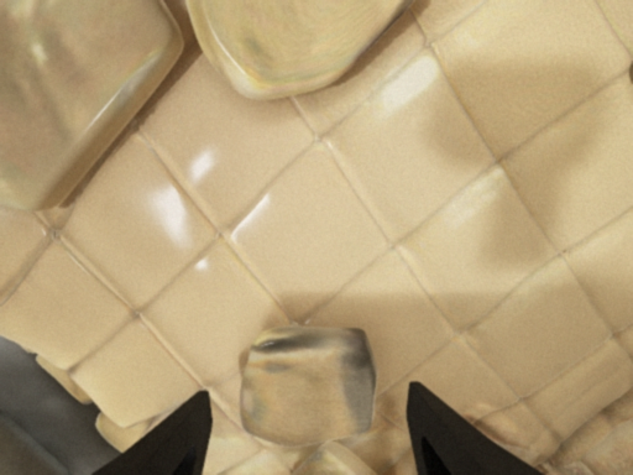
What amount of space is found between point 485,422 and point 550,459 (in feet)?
0.14

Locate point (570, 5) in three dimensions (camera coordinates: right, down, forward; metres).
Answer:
(0.077, -0.070, 0.100)

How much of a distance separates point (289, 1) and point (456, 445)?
114 millimetres

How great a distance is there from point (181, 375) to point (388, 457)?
0.09 meters

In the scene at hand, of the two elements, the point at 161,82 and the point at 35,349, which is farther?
the point at 35,349

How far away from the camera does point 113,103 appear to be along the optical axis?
0.09m

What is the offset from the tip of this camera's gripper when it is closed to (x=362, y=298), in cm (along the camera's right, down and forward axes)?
(1.9, -3.1, 1.0)

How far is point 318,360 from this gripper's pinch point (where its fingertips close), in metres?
0.01

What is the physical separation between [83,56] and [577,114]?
0.15 metres

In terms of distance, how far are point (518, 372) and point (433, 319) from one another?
4.4 centimetres

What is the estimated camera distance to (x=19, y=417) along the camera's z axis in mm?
174

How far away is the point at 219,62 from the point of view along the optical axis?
9.2cm

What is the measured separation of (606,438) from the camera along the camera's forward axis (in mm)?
140

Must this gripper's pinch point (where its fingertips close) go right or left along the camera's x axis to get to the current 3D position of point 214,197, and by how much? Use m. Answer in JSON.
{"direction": "left", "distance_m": 0.031}

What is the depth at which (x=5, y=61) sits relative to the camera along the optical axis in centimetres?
9.0

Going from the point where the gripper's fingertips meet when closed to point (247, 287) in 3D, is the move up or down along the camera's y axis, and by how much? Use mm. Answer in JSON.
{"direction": "up", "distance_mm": 35}

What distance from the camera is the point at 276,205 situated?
109mm

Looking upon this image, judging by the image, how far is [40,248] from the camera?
4.63 inches

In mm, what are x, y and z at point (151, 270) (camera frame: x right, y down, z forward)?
(-57, 11, 115)

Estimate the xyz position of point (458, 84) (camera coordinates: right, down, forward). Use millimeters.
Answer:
(45, -49, 107)

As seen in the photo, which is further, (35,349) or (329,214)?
(35,349)

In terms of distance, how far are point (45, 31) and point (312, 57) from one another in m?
0.07

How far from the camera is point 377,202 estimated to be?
0.11 m

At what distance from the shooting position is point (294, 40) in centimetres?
9.0
